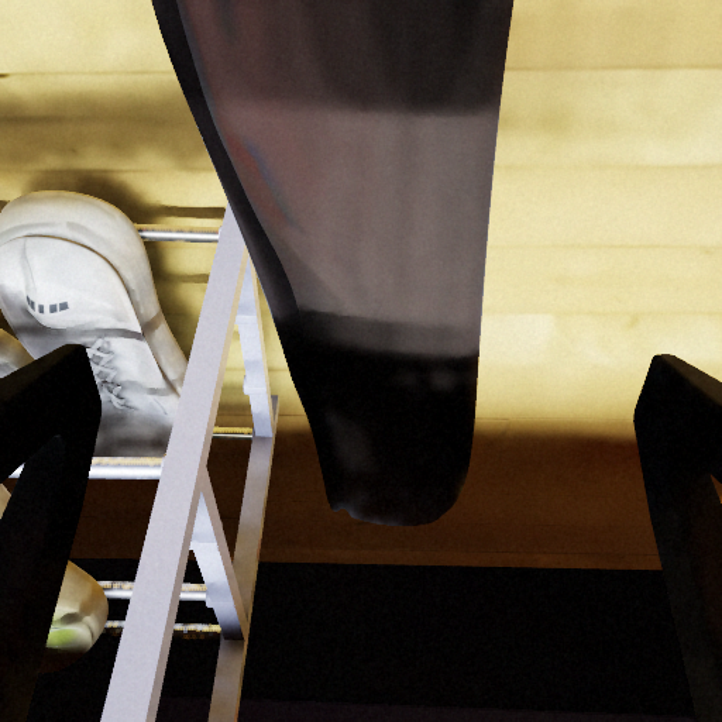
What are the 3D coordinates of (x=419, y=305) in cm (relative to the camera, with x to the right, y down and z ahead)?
(0.7, -0.6, 8.3)

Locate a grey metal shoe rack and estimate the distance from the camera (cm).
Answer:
[231, 281], 40.3 cm

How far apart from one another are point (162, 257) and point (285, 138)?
45.2cm

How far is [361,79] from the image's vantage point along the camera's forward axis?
0.061 meters

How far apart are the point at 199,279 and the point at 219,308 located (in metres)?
0.133

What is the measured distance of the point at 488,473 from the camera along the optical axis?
68.9cm

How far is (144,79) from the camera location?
15.78 inches

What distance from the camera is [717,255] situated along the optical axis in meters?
0.480

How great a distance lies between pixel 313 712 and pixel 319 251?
1.372 metres

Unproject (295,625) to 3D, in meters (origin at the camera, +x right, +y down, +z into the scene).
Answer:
(-0.089, 0.359, 0.996)

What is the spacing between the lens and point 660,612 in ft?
3.020

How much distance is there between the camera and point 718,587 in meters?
0.100

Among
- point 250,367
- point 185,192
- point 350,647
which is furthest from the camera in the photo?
point 350,647

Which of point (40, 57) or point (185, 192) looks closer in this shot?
point (40, 57)

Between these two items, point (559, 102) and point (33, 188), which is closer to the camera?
point (559, 102)

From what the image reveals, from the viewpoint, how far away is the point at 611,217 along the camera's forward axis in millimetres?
460

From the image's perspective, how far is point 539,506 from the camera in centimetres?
73.3
